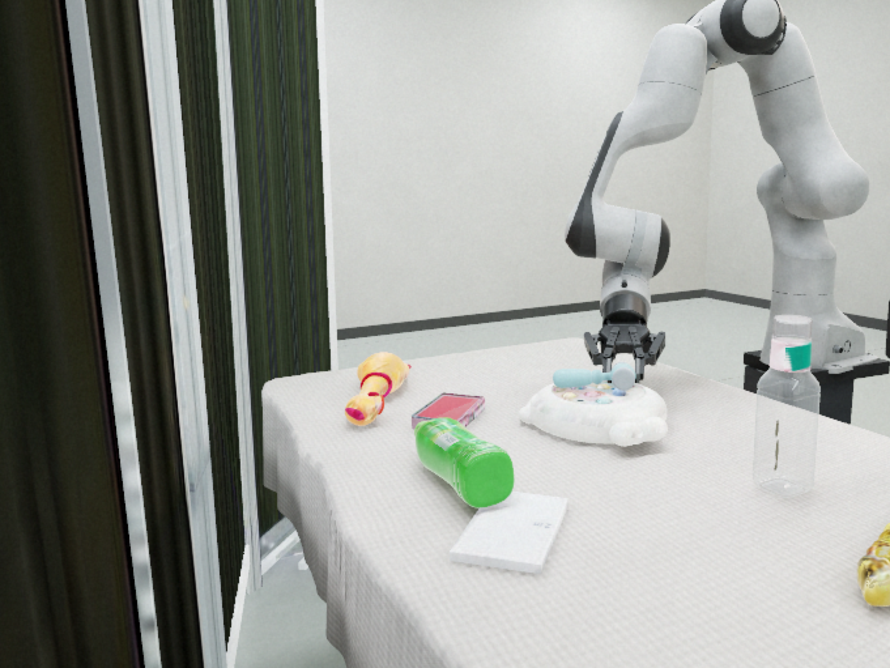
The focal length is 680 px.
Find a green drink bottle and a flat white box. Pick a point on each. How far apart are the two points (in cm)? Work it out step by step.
Green drink bottle: pixel (481, 477), depth ≈ 75.2 cm
Flat white box: pixel (532, 530), depth ≈ 70.5 cm
Offset across the image ≈ 6.9 cm
Depth offset = 75.2 - 70.5 = 4.7 cm
Straight-line distance = √(offset across the image² + depth offset²) = √(6.9² + 4.7²) = 8.3 cm
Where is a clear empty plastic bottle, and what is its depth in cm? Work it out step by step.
Location: (773, 456)
Opposite edges: (781, 496), (792, 342)
Span in pixels = √((792 - 781)² + (496 - 342)²) = 154 px
Physical span ≈ 18.1 cm
Distance = focal length × physical span / span in pixels = 680 × 18.1 / 154 = 79.9 cm
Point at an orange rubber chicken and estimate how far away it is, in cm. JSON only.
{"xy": [379, 375], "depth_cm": 115.9}
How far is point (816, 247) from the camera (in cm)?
124.6
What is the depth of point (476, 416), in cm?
108.0
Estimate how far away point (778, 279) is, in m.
1.29
